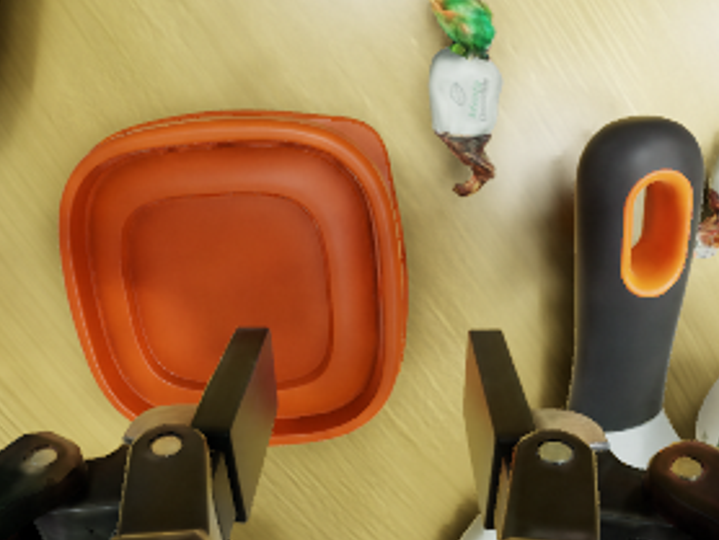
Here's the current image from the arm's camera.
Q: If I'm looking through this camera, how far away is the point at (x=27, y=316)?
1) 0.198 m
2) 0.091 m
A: 1)
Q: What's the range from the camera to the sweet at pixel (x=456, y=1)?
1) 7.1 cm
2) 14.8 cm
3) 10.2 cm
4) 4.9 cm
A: 2)
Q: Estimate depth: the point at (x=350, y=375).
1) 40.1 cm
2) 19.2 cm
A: 2)
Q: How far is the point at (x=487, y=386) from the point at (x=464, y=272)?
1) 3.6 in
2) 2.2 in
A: 1)
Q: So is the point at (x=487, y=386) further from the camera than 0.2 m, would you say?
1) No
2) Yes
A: 1)
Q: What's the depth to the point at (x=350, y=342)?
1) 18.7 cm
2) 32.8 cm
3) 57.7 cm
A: 1)
